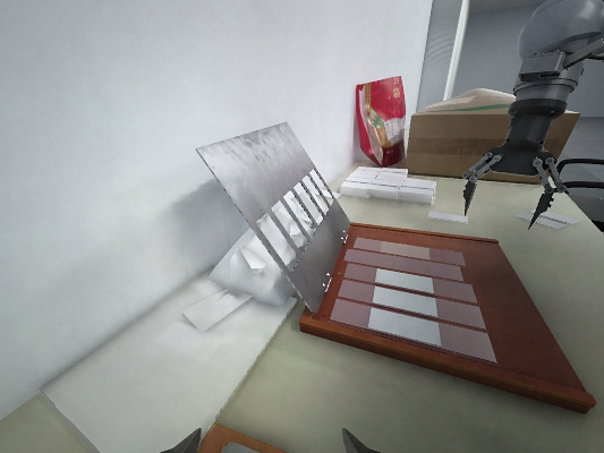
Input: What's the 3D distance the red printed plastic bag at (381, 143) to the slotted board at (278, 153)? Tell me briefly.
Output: 70.4 centimeters
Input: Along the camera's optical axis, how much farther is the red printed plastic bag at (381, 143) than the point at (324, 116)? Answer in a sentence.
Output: It's 26.7 centimeters deeper.
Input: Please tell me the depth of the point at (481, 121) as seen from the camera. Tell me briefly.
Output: 81.4 centimeters, roughly.
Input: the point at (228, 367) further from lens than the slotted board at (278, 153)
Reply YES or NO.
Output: NO
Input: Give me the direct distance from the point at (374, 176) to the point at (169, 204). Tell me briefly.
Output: Around 63.4 centimeters, point to point.
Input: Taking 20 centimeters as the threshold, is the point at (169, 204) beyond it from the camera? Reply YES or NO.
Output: YES
